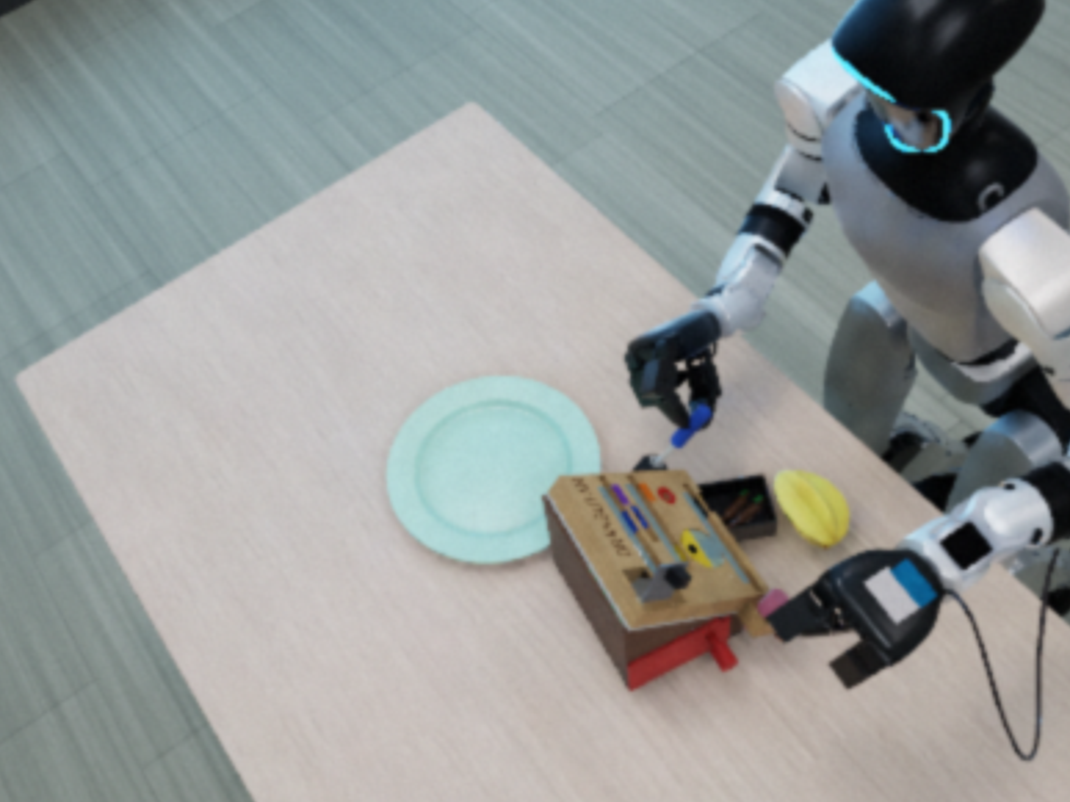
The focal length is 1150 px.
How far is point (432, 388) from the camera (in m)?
1.42
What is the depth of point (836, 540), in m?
1.19
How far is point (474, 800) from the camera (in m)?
1.14
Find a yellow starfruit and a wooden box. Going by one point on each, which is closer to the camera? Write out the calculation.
Yellow starfruit: pixel (803, 507), depth ≈ 120.3 cm
Wooden box: pixel (593, 535), depth ≈ 108.4 cm
Compare the depths: 108.4 < 120.3
Closer to the camera: wooden box
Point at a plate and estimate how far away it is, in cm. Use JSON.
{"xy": [487, 427], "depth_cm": 136.7}
